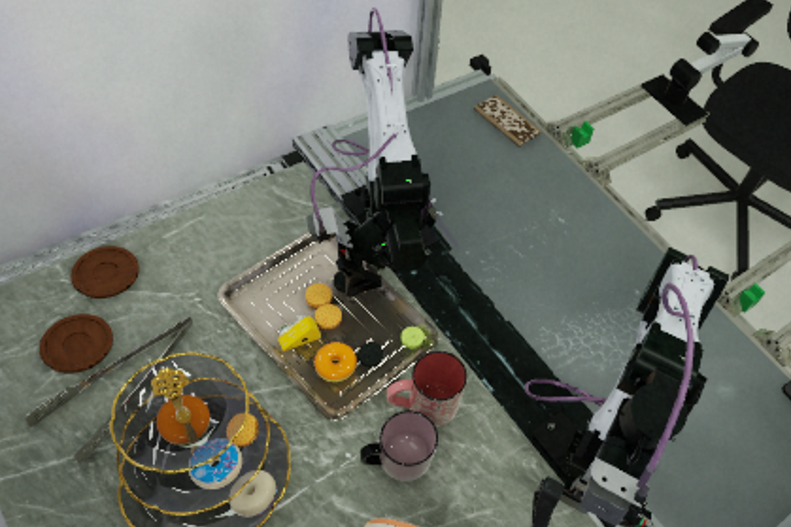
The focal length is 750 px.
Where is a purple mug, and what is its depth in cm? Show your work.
Position in the image: (414, 433)
Edges: (384, 470), (430, 420)
Span in pixels = sqrt((430 - 384)^2 + (470 - 420)^2) = 68 px
Real span ≈ 10.5 cm
Depth = focal length * real span / span in pixels = 750 * 10.5 / 68 = 115.8 cm
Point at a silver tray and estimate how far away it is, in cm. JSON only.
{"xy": [278, 295], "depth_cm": 135.7}
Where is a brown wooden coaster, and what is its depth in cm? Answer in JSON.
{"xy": [84, 335], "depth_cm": 125.2}
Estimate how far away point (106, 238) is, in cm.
140.6
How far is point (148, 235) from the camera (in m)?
1.390
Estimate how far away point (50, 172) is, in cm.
128.5
